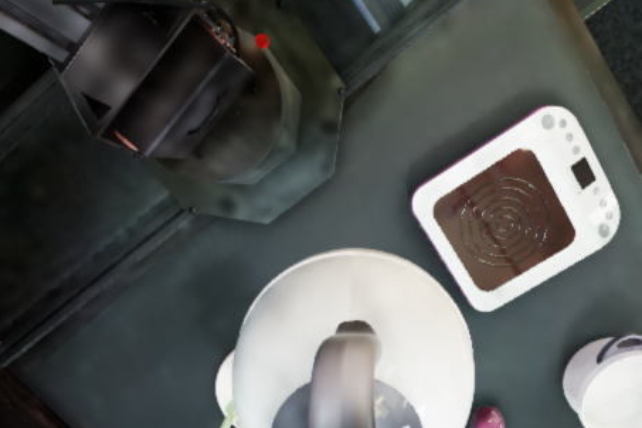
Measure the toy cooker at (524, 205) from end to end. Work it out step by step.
True size ≈ 18.3 cm
Edges: (440, 257), (598, 160)
Size in pixels = sqrt((598 - 440)^2 + (257 - 160)^2) = 185 px
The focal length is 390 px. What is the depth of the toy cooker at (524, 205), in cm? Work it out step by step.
Depth = focal length * true size / size in pixels = 390 * 18.3 / 185 = 38.6 cm
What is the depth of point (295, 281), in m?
0.175
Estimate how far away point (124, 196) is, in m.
0.425
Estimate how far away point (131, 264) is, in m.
0.436
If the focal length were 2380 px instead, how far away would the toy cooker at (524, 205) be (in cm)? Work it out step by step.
Depth = focal length * true size / size in pixels = 2380 * 18.3 / 185 = 235.4 cm
